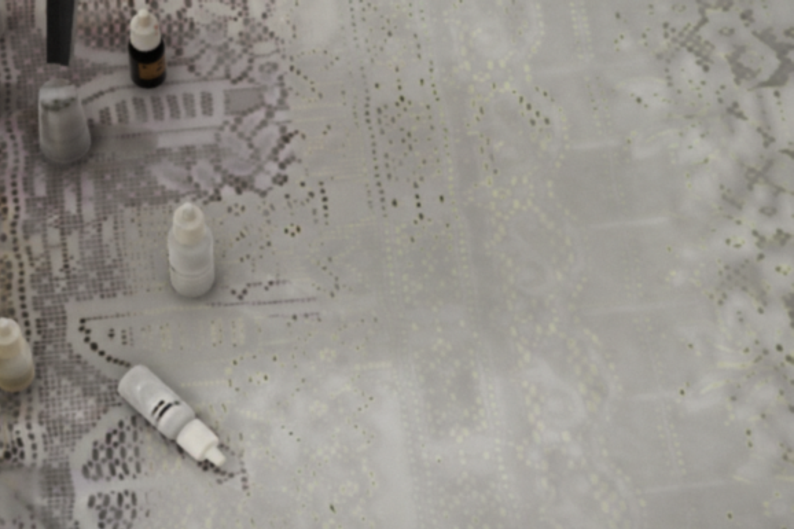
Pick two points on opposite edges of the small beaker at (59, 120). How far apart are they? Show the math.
Real span ≈ 2.8 cm
Opposite edges: (39, 121), (86, 119)
Span in the image = √((86 − 39)² + (121 − 119)²) = 47 px
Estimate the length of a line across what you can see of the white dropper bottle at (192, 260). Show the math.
Real span ≈ 2.6 cm
Opposite edges: (169, 262), (212, 259)
Span in the image = √((212 − 169)² + (262 − 259)²) = 43 px
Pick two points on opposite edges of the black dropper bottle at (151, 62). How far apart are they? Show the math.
Real span ≈ 2.3 cm
Opposite edges: (129, 64), (166, 61)
Span in the image = √((166 − 129)² + (64 − 61)²) = 37 px
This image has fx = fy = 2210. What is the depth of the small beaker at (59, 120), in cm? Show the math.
Distance from the camera = focal length × real span / span in the image = 2210 × 2.8 / 47 = 131.7 cm
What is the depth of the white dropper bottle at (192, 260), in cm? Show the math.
Distance from the camera = focal length × real span / span in the image = 2210 × 2.6 / 43 = 133.6 cm
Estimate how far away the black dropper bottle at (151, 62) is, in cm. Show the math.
Distance from the camera = focal length × real span / span in the image = 2210 × 2.3 / 37 = 137.4 cm
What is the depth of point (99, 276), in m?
1.325
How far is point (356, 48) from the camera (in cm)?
141.2
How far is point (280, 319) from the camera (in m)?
1.315
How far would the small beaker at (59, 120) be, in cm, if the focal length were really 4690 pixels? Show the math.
Distance from the camera = focal length × real span / span in the image = 4690 × 2.8 / 47 = 279.4 cm
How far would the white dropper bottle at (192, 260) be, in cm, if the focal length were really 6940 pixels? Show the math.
Distance from the camera = focal length × real span / span in the image = 6940 × 2.6 / 43 = 419.6 cm
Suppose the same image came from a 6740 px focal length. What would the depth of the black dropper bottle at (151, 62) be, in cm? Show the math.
Distance from the camera = focal length × real span / span in the image = 6740 × 2.3 / 37 = 419.0 cm
